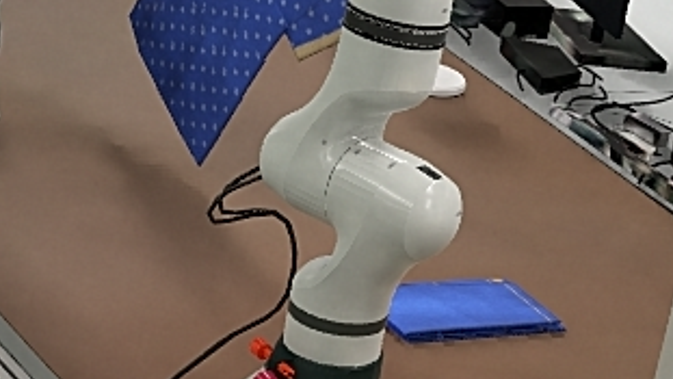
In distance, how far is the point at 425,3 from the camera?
296.2 centimetres

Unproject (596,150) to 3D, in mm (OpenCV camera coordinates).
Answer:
(408, -61, 4416)

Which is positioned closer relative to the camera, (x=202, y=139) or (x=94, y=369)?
(x=94, y=369)

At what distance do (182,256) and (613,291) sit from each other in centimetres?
60.5

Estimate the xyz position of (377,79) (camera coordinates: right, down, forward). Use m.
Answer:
(0.044, -0.117, 2.982)

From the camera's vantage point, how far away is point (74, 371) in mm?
3343

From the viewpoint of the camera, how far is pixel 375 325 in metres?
3.091

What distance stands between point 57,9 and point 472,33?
746mm

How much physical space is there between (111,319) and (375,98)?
655 mm

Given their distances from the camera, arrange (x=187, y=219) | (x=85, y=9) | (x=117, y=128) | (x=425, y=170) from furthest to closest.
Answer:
1. (x=85, y=9)
2. (x=117, y=128)
3. (x=187, y=219)
4. (x=425, y=170)

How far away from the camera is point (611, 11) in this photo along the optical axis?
188.91 inches

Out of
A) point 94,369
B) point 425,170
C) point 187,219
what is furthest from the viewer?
point 187,219

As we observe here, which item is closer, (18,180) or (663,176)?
(18,180)

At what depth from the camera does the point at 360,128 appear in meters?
3.055

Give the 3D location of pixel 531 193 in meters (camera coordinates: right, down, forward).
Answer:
(0.289, 0.006, 4.177)

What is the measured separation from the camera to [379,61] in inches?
117.19

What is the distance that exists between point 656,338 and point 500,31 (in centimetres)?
123.6

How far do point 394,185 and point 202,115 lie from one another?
1000 mm

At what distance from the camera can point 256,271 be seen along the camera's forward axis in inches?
146.48

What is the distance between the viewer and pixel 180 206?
3.890 m

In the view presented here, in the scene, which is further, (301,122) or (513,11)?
(513,11)

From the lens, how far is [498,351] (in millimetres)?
3611

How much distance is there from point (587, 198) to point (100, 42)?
0.840 m
